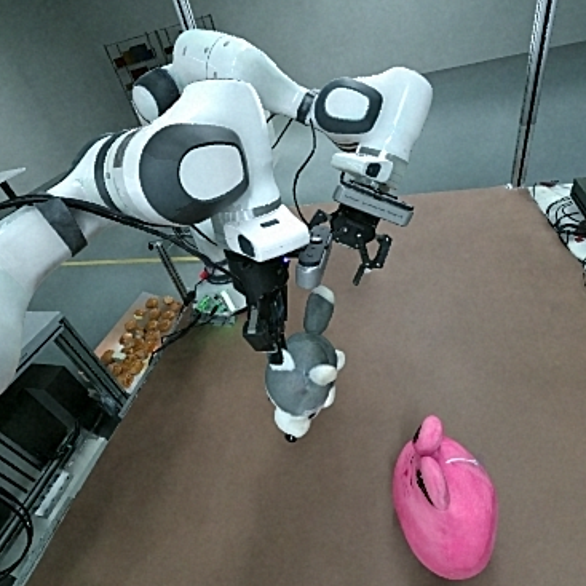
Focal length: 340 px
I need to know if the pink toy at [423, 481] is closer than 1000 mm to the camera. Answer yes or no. Yes.
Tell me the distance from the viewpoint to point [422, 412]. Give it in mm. About 799 mm.
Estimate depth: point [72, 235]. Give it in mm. About 319 mm.
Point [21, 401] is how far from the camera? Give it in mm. About 1411 mm.
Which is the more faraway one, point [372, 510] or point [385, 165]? Point [372, 510].
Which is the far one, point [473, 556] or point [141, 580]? Point [141, 580].
